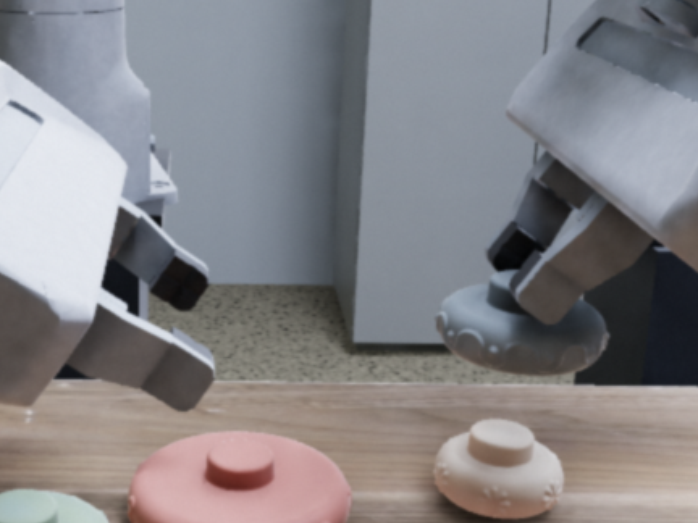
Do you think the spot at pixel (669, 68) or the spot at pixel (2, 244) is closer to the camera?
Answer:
The spot at pixel (2, 244).
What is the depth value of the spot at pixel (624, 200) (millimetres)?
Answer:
360 millimeters.
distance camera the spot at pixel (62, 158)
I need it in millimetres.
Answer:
417 millimeters.
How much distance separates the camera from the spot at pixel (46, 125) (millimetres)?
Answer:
446 millimeters.
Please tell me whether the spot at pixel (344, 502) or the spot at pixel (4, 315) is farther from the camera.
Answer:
The spot at pixel (344, 502).
